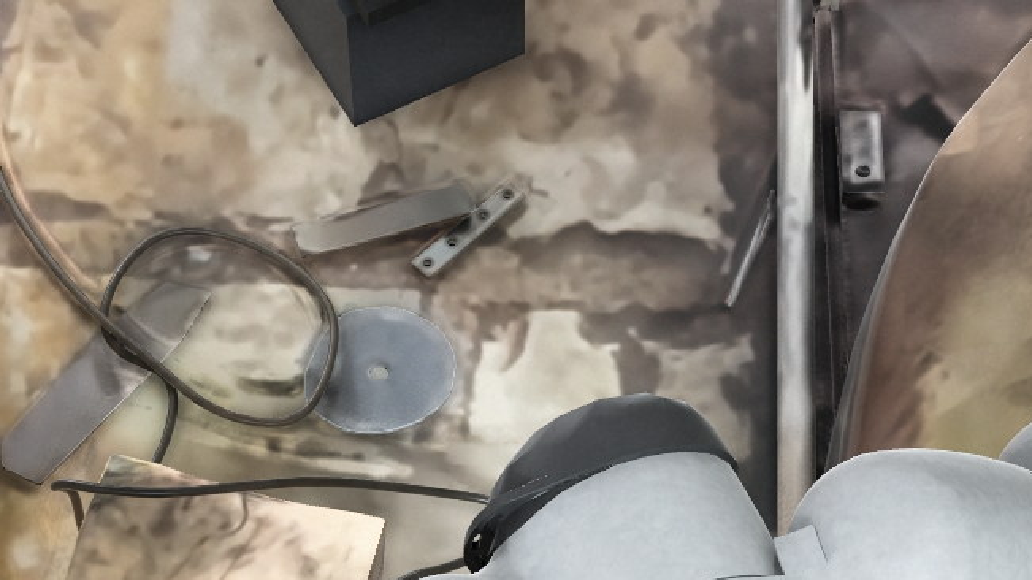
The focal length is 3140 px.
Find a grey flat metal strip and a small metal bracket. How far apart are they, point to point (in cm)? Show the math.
Grey flat metal strip: pixel (95, 400), depth ≈ 212.0 cm
Small metal bracket: pixel (864, 152), depth ≈ 223.5 cm
Difference in the image plane ≈ 55.7 cm
Depth difference = 223.5 - 212.0 = 11.5 cm
Distance = sqrt(difference in the image plane^2 + depth difference^2) = sqrt(55.7^2 + 11.5^2) = 56.9 cm
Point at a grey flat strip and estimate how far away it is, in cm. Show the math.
Location: (398, 213)
Edge pixels: (296, 243), (472, 197)
Apparent span = sqrt((472 - 296)^2 + (243 - 197)^2) = 182 px
True span ≈ 12.9 cm
Distance from the camera = focal length * true span / apparent span = 3140 * 12.9 / 182 = 222.6 cm
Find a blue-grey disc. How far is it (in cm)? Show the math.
Location: (412, 392)
Edge pixels: (336, 360), (451, 391)
Apparent span = sqrt((451 - 336)^2 + (391 - 360)^2) = 119 px
True span ≈ 8.3 cm
Distance from the camera = focal length * true span / apparent span = 3140 * 8.3 / 119 = 219.0 cm
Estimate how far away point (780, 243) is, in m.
2.192
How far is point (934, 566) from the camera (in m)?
1.276
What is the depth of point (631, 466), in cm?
129.6
